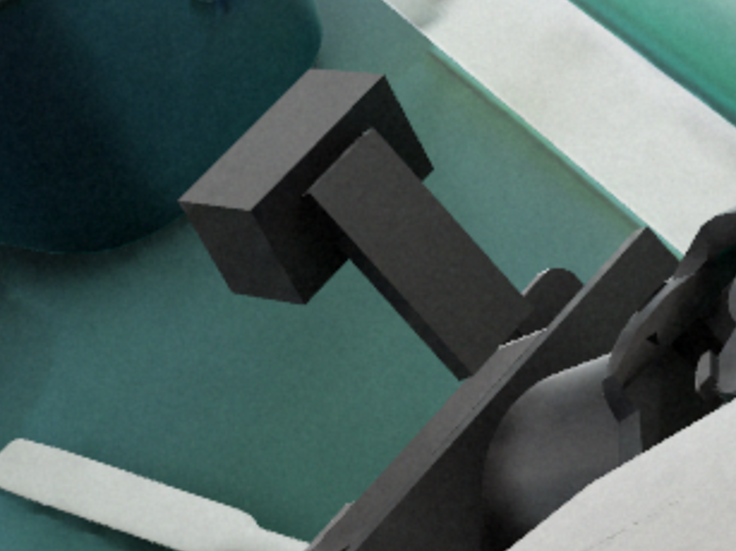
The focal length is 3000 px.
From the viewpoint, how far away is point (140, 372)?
0.83 metres

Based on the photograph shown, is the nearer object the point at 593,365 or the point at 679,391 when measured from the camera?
the point at 679,391

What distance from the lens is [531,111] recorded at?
855mm

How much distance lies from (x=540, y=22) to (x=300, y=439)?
174mm

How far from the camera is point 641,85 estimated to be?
0.85 m

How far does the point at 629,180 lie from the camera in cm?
81.4

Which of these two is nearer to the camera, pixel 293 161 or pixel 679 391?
pixel 679 391

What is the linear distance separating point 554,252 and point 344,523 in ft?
0.68

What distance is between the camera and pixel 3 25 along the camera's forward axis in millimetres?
809

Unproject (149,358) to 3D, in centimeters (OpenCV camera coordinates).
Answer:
(-6.0, 2.3, 82.9)

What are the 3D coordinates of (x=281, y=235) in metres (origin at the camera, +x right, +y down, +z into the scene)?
(-0.017, -0.008, 0.578)

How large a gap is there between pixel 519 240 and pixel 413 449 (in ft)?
0.65

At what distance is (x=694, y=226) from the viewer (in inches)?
31.05

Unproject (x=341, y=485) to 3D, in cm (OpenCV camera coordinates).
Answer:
(-0.7, 5.3, 75.8)

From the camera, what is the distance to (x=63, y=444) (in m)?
0.81

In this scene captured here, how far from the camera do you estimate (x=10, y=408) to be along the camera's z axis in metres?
0.83

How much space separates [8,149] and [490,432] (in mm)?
281

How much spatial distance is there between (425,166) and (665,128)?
0.774ft

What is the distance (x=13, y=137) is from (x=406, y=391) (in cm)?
14.2

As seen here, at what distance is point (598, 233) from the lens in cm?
79.9
